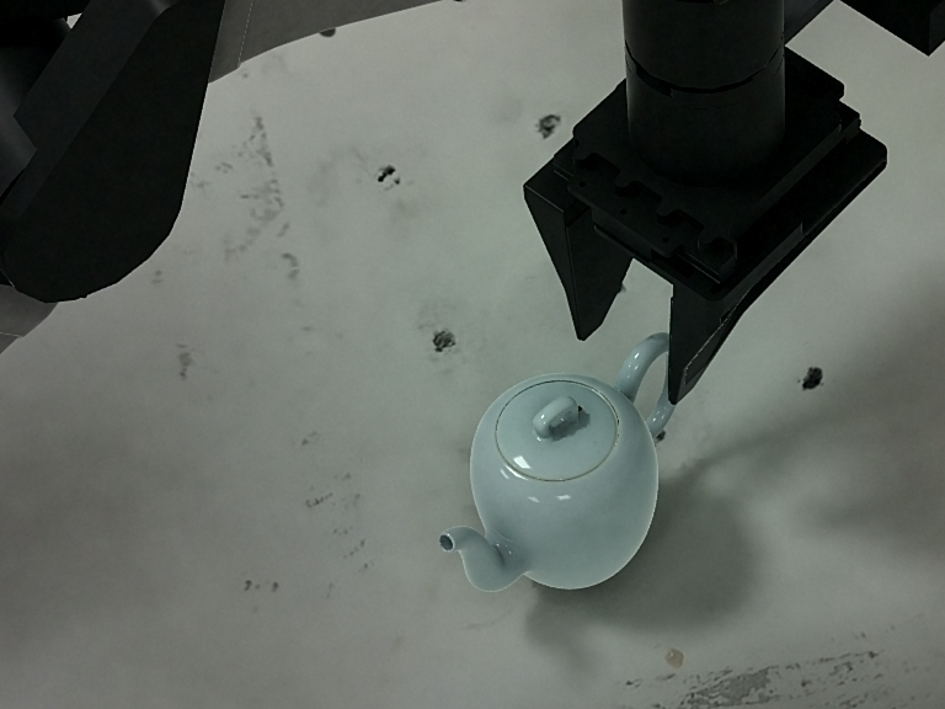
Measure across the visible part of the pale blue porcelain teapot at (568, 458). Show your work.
True span ≈ 7.2 cm
Edge pixels: (477, 426), (656, 490)
Span in the image = √((656 − 477)² + (490 − 426)²) = 190 px
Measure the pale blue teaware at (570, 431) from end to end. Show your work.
True span ≈ 4.6 cm
Edge pixels: (496, 431), (618, 431)
Span in the image = 618 − 496 = 122 px
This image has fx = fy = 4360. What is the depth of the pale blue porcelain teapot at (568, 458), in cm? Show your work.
Depth = focal length × true span ÷ span in the image = 4360 × 7.2 ÷ 190 = 165.2 cm
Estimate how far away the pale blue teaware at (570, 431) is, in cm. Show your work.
Depth = focal length × true span ÷ span in the image = 4360 × 4.6 ÷ 122 = 164.4 cm
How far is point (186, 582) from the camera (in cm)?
168.9
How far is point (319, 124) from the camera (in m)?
1.817
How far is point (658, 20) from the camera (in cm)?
150.3
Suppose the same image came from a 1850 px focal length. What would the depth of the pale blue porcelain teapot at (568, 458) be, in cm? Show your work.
Depth = focal length × true span ÷ span in the image = 1850 × 7.2 ÷ 190 = 70.1 cm
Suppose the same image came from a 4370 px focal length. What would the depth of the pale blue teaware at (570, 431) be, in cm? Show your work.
Depth = focal length × true span ÷ span in the image = 4370 × 4.6 ÷ 122 = 164.8 cm
